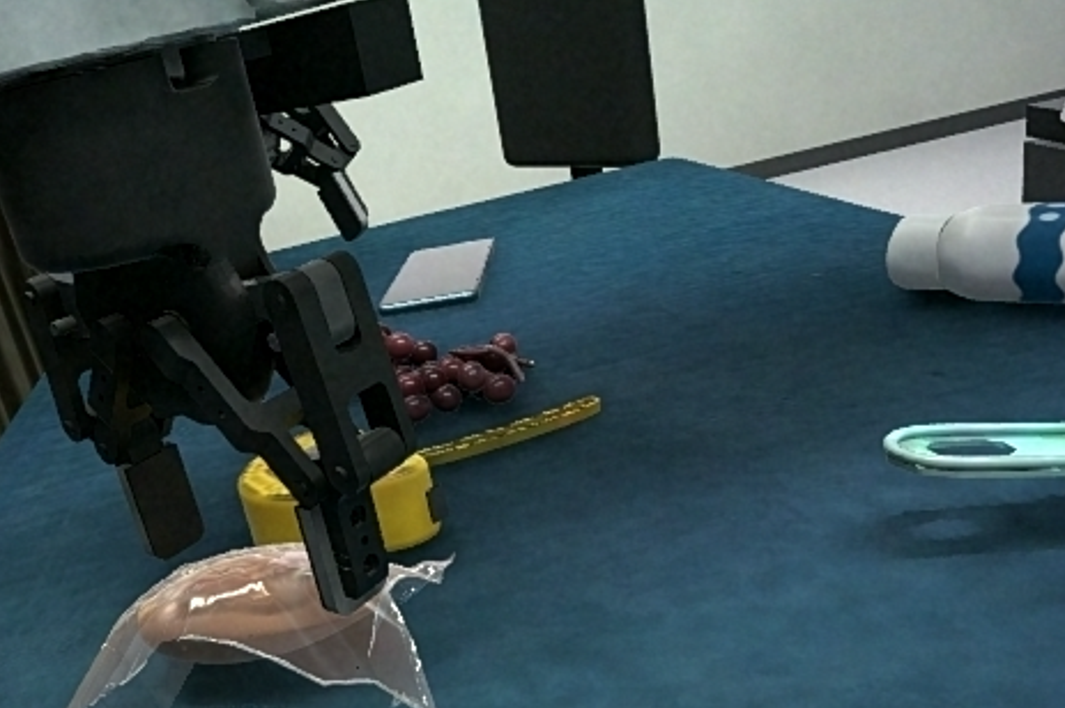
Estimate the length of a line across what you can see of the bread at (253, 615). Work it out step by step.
Physical size ≈ 5.1 cm
Endpoints: (252, 547), (256, 707)
Size in the image = sqrt((256 - 252)^2 + (707 - 547)^2) = 160 px
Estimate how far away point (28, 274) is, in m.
1.413
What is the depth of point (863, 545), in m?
0.341
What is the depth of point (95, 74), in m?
0.247
